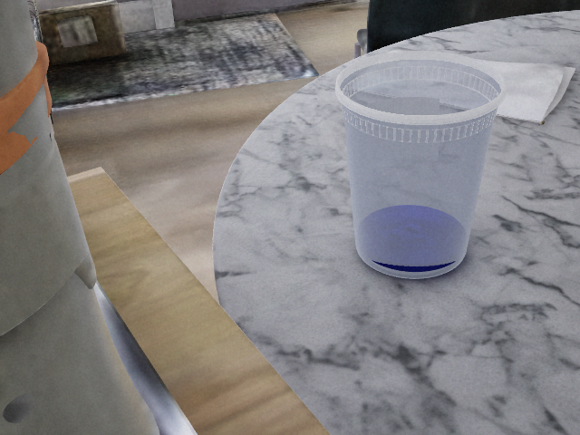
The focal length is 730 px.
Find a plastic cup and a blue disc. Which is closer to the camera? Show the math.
Plastic cup: at (416, 155), depth ~ 47.6 cm
Blue disc: at (401, 267), depth ~ 53.6 cm
Compare the depths: 47.6 < 53.6
Answer: plastic cup
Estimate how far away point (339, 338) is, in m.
0.492
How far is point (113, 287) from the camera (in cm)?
46.7
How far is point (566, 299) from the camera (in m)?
0.516
